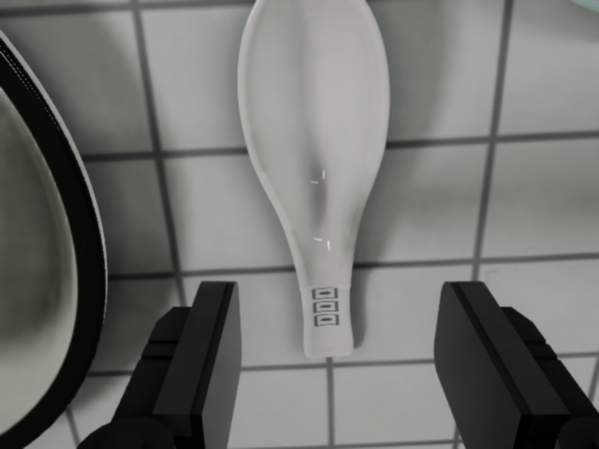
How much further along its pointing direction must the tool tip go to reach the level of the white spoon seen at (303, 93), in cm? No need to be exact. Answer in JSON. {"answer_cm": 5}
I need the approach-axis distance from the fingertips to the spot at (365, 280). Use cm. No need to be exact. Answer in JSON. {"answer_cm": 6}
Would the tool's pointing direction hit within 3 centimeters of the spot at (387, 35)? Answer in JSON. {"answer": false}
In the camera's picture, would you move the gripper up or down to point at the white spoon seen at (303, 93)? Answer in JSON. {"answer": "up"}
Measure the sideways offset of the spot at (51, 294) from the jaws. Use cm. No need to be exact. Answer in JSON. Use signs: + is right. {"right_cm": -8}
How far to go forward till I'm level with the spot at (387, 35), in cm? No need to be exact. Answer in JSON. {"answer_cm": 6}
